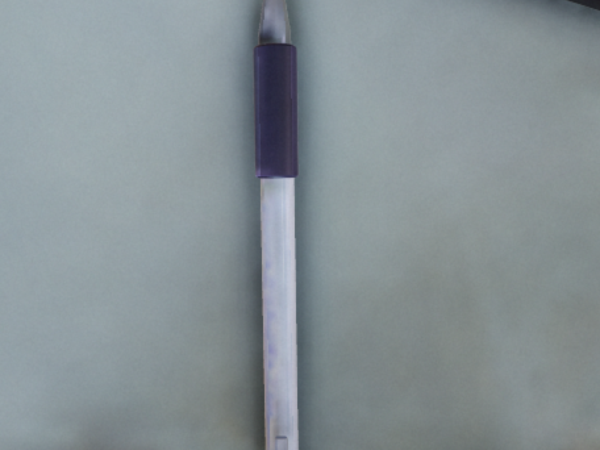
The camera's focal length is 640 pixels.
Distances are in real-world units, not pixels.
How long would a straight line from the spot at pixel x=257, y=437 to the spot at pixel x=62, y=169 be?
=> Roughly 3.1 inches.
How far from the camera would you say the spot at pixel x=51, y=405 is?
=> Roughly 6.1 inches.
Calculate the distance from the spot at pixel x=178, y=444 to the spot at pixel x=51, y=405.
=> Roughly 1.3 inches.
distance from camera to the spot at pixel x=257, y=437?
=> Roughly 6.0 inches.
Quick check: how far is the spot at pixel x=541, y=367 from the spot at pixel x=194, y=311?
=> Roughly 3.3 inches.
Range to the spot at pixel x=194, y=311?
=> Roughly 6.0 inches.
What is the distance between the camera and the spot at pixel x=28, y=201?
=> Roughly 5.9 inches.
